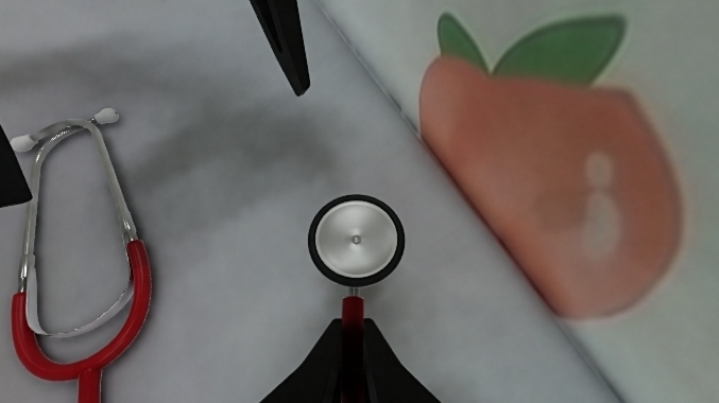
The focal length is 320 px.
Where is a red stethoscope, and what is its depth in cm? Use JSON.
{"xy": [29, 327], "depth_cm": 16.9}
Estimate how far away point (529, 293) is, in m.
0.18
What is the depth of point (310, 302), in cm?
17.8
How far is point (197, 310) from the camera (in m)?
0.18
